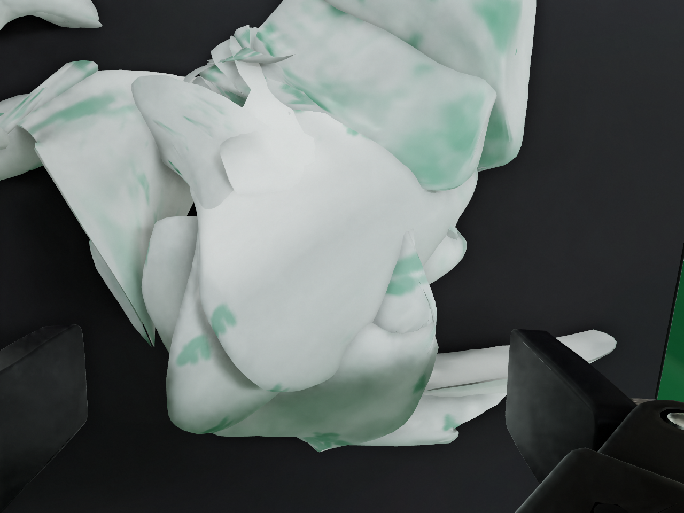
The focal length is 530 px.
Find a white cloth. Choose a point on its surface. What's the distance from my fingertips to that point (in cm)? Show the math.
Where the fingertips would meet: pixel (300, 347), depth ~ 12.3 cm
White cloth: pixel (337, 308), depth ~ 9.6 cm
Ahead = object depth - fingertip depth = 9.6 - 12.3 = -2.7 cm
Right of the fingertips ~ 0.9 cm
Down from the fingertips ~ -1.2 cm
Straight-line distance = sqrt(ahead**2 + right**2 + down**2) = sqrt((-2.7)**2 + 0.9**2 + (-1.2)**2) = 3.1 cm
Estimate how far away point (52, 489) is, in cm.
15.2
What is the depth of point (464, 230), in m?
0.148
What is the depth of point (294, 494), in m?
0.170
